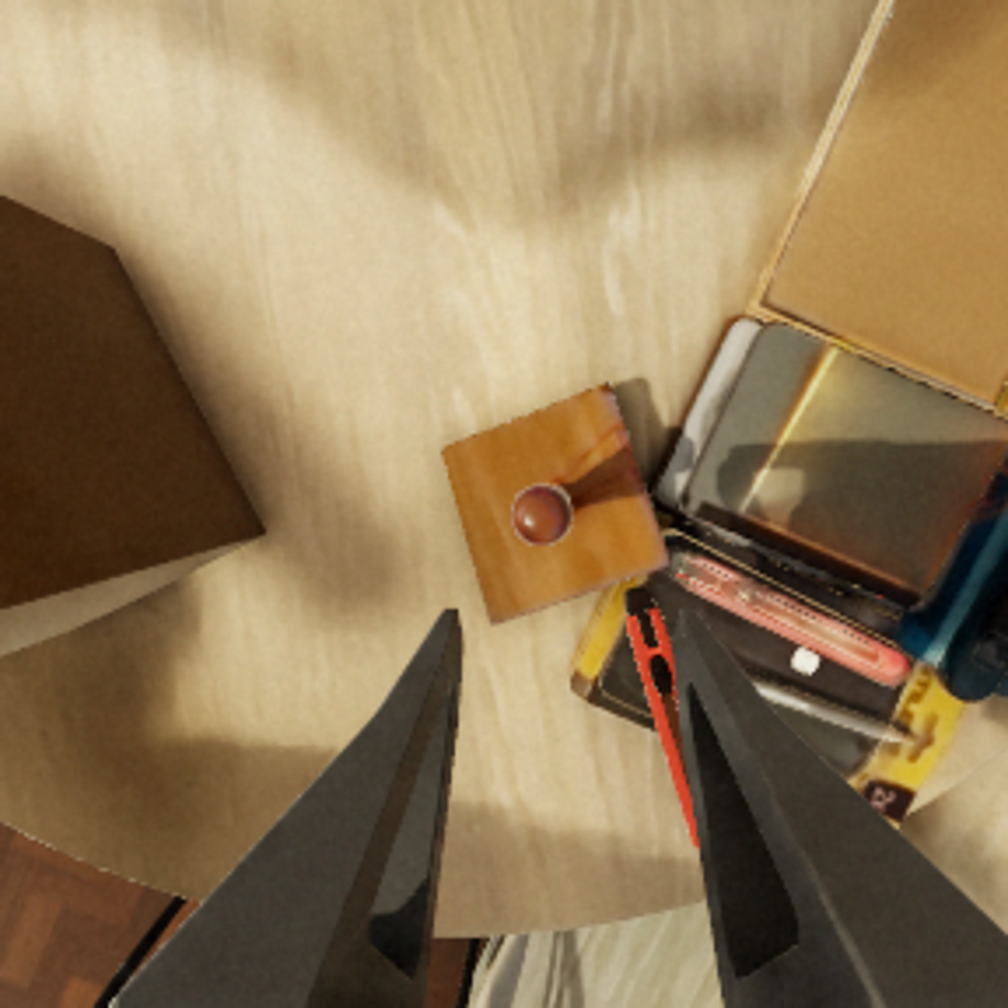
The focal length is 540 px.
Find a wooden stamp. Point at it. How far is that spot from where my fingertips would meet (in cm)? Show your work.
Where the fingertips would meet: pixel (568, 626), depth: about 12.3 cm
Wooden stamp: pixel (565, 544), depth: about 23.6 cm
Forward = object depth - fingertip depth = 23.6 - 12.3 = 11.3 cm
Right of the fingertips: about 0.3 cm
Down from the fingertips: about -1.0 cm
Straight-line distance = sqrt(forward^2 + right^2 + down^2) = sqrt(11.3^2 + 0.3^2 + (-1.0)^2) = 11.3 cm
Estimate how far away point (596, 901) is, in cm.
27.6
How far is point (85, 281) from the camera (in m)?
0.22
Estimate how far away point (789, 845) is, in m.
0.07
